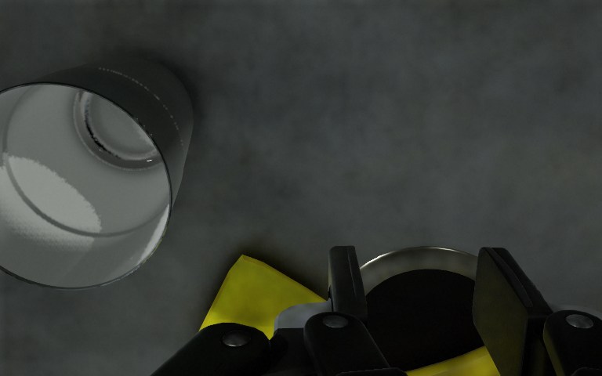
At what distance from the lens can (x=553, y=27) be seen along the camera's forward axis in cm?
27.7

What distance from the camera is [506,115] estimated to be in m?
0.290

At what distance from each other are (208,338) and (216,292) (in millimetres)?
206

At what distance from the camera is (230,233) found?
30.8 centimetres

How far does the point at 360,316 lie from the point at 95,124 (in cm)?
19.8

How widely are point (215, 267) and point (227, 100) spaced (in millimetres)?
83

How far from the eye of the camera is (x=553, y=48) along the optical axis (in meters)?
0.280

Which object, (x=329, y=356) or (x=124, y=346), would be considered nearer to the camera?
(x=329, y=356)

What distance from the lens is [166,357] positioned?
1.086ft

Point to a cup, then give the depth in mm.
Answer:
(132, 135), 290 mm

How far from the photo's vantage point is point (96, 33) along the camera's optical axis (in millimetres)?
276

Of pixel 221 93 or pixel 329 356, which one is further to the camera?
pixel 221 93

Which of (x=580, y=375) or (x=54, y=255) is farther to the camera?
(x=54, y=255)

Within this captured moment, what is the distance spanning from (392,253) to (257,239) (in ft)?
0.215

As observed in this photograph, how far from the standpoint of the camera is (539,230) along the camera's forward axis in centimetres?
30.9

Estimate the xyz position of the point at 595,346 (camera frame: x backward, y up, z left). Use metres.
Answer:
(-0.112, -0.028, -0.051)

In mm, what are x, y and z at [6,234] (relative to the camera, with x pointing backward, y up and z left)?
(-217, -16, 99)

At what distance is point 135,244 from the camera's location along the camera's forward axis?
0.740ft
